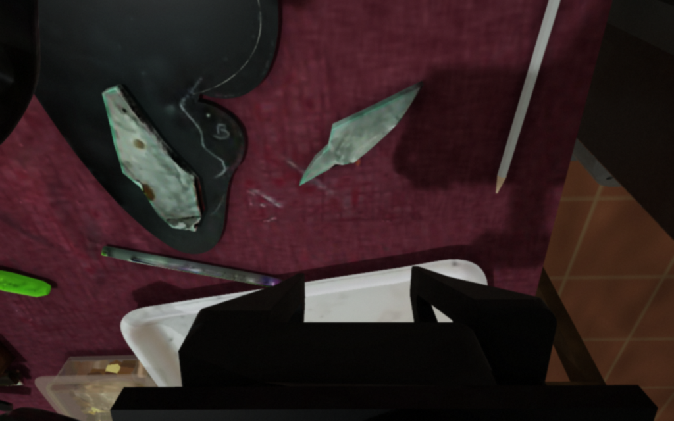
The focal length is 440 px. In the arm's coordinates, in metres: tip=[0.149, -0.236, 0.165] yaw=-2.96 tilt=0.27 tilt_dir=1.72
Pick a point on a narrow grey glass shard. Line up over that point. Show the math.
Narrow grey glass shard: at (347, 131)
Spot straight below the gripper: (352, 157)
Error right in the picture ~ -0.004 m
Error up in the picture ~ 0.018 m
Picture right, in the arm's axes = (cos(yaw), sin(yaw)) = (cos(-2.96), sin(-2.96)) = (-0.984, -0.181)
Picture up, in the arm's axes = (-sin(yaw), cos(yaw)) = (0.181, -0.984)
Move = error right * picture right + error up * picture up = -0.004 * (-0.984, -0.181) + 0.018 * (0.181, -0.984) = (0.007, -0.017) m
Goal = tip + move = (0.149, -0.236) + (0.007, -0.017) = (0.156, -0.253) m
Length of the move = sqrt(0.007**2 + (-0.017)**2) = 0.018 m
Already lined up (within 0.02 m)? 0.018 < 0.02, so yes
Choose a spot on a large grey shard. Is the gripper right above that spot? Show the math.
Large grey shard: at (142, 155)
Spot straight below the gripper: (352, 157)
Error right in the picture ~ -0.131 m
Error up in the picture ~ 0.003 m
Picture right, in the arm's axes = (cos(yaw), sin(yaw)) = (cos(-2.96), sin(-2.96)) = (-0.984, -0.181)
Picture up, in the arm's axes = (-sin(yaw), cos(yaw)) = (0.181, -0.984)
Move = error right * picture right + error up * picture up = -0.131 * (-0.984, -0.181) + 0.003 * (0.181, -0.984) = (0.129, 0.021) m
Goal = tip + move = (0.149, -0.236) + (0.129, 0.021) = (0.278, -0.215) m
Length of the move = sqrt(0.129**2 + 0.021**2) = 0.131 m
Lined up (within 0.02 m)? 0.131 >= 0.02, so no
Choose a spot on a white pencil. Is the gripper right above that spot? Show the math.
White pencil: at (508, 156)
Spot straight below the gripper: (352, 157)
Error right in the picture ~ 0.098 m
Error up in the picture ~ 0.000 m
Picture right, in the arm's axes = (cos(yaw), sin(yaw)) = (cos(-2.96), sin(-2.96)) = (-0.984, -0.181)
Picture up, in the arm's axes = (-sin(yaw), cos(yaw)) = (0.181, -0.984)
Move = error right * picture right + error up * picture up = 0.098 * (-0.984, -0.181) + 0.000 * (0.181, -0.984) = (-0.096, -0.018) m
Goal = tip + move = (0.149, -0.236) + (-0.096, -0.018) = (0.053, -0.254) m
Length of the move = sqrt((-0.096)**2 + (-0.018)**2) = 0.098 m
Lined up (within 0.02 m)? 0.098 >= 0.02, so no
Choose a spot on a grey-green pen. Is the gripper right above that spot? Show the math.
Grey-green pen: at (156, 262)
Spot straight below the gripper: (352, 157)
Error right in the picture ~ -0.146 m
Error up in the picture ~ -0.090 m
Picture right, in the arm's axes = (cos(yaw), sin(yaw)) = (cos(-2.96), sin(-2.96)) = (-0.984, -0.181)
Picture up, in the arm's axes = (-sin(yaw), cos(yaw)) = (0.181, -0.984)
Move = error right * picture right + error up * picture up = -0.146 * (-0.984, -0.181) + (-0.090) * (0.181, -0.984) = (0.127, 0.115) m
Goal = tip + move = (0.149, -0.236) + (0.127, 0.115) = (0.276, -0.121) m
Length of the move = sqrt(0.127**2 + 0.115**2) = 0.171 m
Lined up (within 0.02 m)? 0.171 >= 0.02, so no
